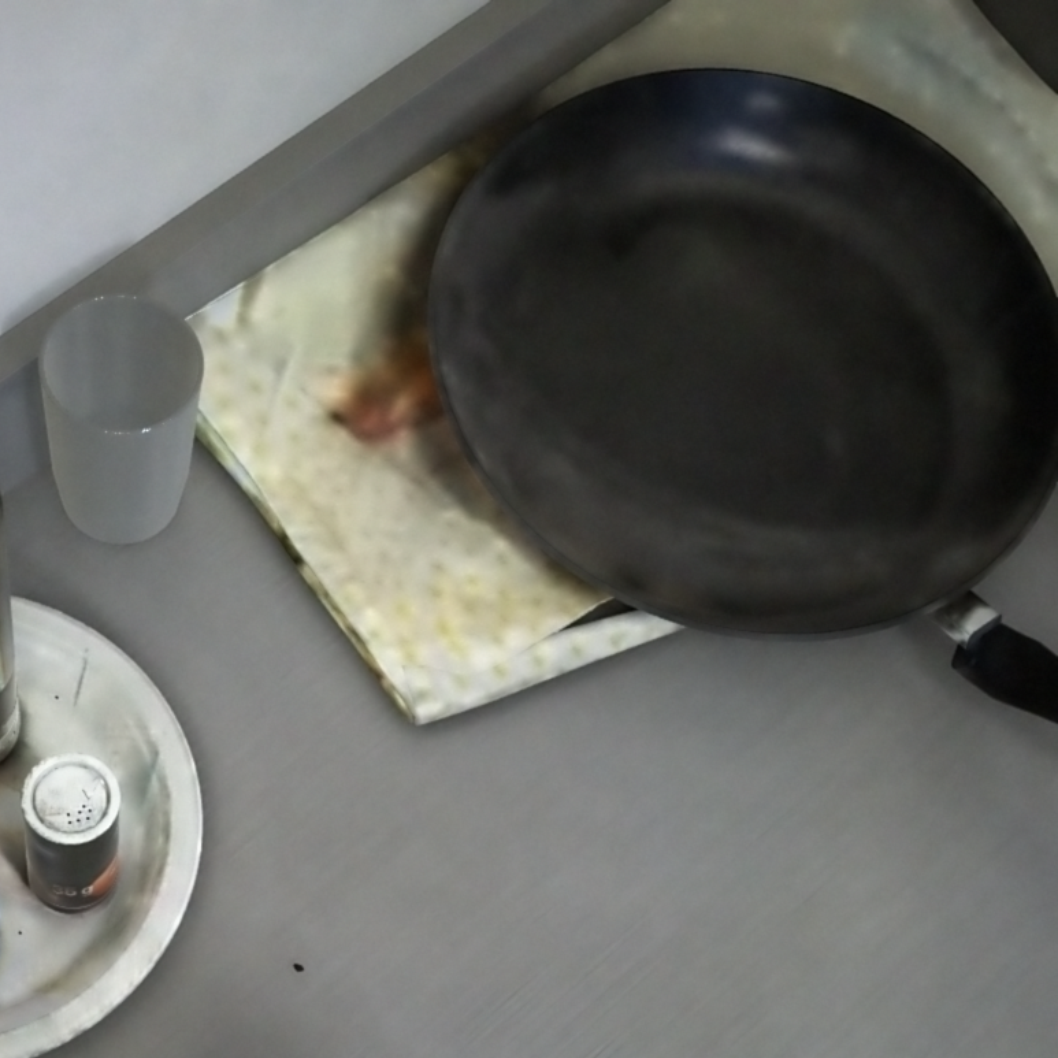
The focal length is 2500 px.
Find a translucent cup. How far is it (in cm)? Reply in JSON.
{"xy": [104, 368], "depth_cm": 114.6}
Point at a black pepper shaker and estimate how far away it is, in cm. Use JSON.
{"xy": [80, 856], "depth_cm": 103.6}
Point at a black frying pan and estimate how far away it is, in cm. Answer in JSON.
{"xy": [675, 245], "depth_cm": 126.9}
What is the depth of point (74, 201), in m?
1.067
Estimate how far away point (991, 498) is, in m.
1.203
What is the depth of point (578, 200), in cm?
126.2
